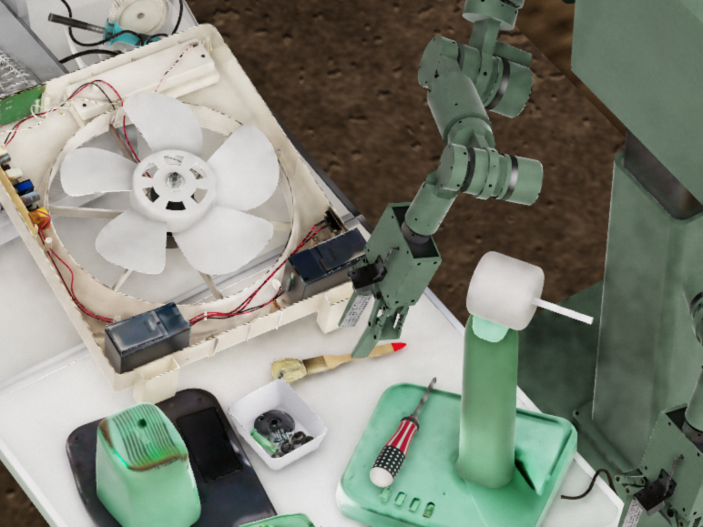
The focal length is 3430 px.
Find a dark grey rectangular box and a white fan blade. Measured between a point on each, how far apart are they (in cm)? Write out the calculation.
Dark grey rectangular box: at (146, 331), depth: about 429.1 cm
White fan blade: at (213, 242), depth: about 439.0 cm
Difference in the image plane: about 13.8 cm
Depth difference = 439.0 - 429.1 = 9.9 cm
Distance = sqrt(difference in the image plane^2 + depth difference^2) = sqrt(13.8^2 + 9.9^2) = 17.0 cm
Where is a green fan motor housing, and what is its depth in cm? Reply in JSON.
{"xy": [133, 456], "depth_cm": 412.2}
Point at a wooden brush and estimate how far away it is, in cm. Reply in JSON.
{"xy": [311, 365], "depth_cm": 438.9}
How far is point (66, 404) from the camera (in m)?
4.375
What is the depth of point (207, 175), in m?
4.431
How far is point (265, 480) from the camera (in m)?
4.282
